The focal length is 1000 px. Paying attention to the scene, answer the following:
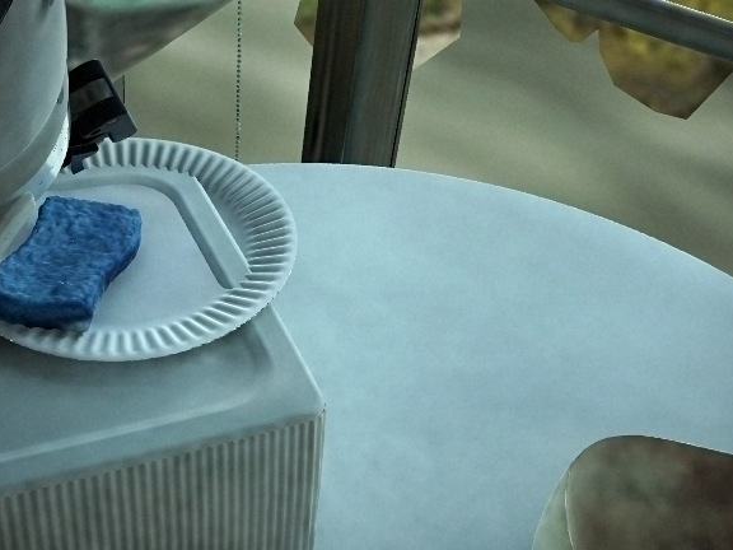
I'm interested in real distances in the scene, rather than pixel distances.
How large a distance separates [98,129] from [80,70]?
1.02 inches

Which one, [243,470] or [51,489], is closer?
[51,489]

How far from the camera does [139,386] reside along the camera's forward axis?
1.816 ft

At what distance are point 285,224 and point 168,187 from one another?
91 mm

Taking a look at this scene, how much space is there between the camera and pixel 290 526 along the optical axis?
0.595m

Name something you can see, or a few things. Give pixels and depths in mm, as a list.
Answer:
- blue sponge (74, 259): 600 mm

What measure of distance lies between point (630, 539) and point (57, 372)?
383mm

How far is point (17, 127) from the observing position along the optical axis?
0.804ft

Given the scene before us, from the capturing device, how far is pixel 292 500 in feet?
1.908

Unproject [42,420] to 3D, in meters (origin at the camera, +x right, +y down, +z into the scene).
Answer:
(-0.171, 0.077, 0.526)

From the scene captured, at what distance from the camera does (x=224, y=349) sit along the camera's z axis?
585 mm

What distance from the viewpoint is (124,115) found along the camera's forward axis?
435 millimetres

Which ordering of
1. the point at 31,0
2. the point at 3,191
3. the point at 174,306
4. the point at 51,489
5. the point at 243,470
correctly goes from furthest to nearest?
the point at 174,306
the point at 243,470
the point at 51,489
the point at 3,191
the point at 31,0

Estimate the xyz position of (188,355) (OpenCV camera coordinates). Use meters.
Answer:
(-0.103, 0.047, 0.577)

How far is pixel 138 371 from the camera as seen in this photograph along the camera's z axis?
1.844ft

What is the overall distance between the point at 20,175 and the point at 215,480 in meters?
0.280

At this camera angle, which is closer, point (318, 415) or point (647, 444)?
point (318, 415)

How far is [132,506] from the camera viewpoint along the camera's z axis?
20.70 inches
